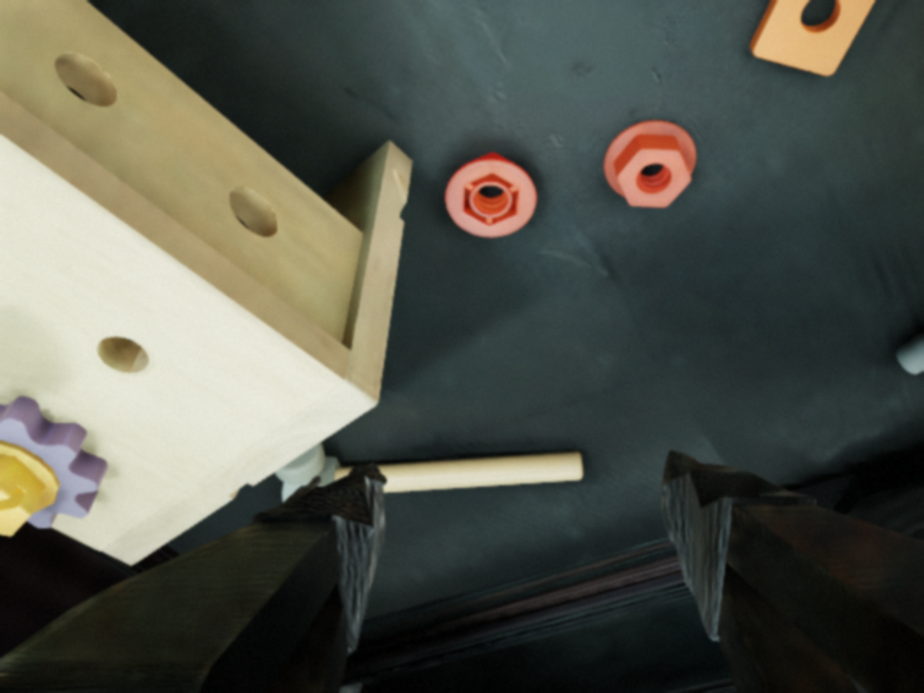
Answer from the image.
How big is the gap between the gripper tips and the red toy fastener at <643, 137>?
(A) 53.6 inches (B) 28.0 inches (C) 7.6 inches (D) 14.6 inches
C
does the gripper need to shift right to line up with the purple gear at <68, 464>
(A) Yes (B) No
B
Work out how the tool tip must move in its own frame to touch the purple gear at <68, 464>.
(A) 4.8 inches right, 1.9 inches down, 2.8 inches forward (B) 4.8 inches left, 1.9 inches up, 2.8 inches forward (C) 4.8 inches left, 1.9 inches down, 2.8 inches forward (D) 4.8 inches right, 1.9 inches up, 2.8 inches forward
C
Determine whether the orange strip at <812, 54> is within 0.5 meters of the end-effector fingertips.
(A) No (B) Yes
B
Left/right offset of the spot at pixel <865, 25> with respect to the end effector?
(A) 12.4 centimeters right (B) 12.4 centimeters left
A
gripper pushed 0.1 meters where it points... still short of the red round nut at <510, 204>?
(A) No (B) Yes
B
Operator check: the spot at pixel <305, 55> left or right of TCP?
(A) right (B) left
B
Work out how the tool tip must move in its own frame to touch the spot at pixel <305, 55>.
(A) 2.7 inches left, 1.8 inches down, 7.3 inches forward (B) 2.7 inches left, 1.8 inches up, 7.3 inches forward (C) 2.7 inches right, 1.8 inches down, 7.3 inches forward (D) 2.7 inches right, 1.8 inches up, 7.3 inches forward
B
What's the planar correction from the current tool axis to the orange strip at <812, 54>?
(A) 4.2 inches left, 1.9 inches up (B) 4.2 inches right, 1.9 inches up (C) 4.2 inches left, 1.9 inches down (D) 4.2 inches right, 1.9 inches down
B
